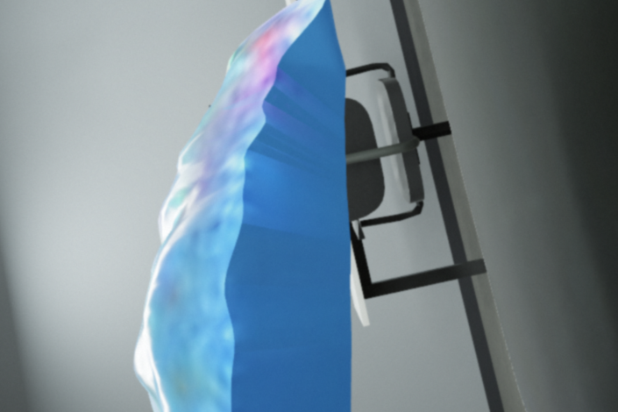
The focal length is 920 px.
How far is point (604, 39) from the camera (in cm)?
28.3
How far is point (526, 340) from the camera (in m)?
0.501
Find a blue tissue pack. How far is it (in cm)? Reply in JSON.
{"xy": [265, 296], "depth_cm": 17.6}
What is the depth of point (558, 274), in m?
0.401
